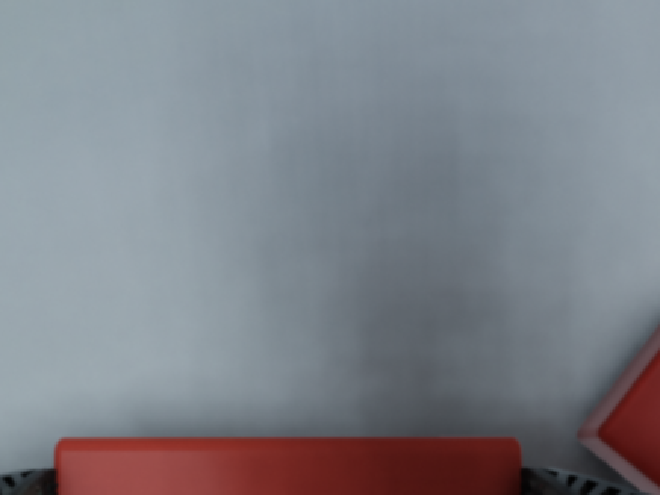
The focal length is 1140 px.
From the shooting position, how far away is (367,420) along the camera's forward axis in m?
0.200

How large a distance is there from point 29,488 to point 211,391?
0.219 ft

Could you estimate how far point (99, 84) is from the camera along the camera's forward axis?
0.208 meters

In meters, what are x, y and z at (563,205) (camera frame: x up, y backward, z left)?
(0.008, -0.210, -0.042)

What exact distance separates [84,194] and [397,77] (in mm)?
62

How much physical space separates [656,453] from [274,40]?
0.323 ft

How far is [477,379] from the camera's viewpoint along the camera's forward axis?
0.203 m

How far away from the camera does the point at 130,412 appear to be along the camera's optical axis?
197mm

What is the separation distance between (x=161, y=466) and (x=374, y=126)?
0.088 metres

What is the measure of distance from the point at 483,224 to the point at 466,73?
29mm

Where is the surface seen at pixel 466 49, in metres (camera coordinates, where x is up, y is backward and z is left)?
(0.037, -0.214, -0.025)

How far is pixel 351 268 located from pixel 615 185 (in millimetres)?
51

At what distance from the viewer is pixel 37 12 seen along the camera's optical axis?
0.210 m

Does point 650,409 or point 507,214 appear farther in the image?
point 507,214

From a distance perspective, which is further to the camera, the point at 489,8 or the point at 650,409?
the point at 489,8

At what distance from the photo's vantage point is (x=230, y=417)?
0.651ft

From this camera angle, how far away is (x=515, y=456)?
147mm

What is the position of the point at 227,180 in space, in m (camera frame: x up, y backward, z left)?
(0.012, -0.206, 0.019)

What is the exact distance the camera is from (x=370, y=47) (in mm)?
213

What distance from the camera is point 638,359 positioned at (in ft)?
0.655
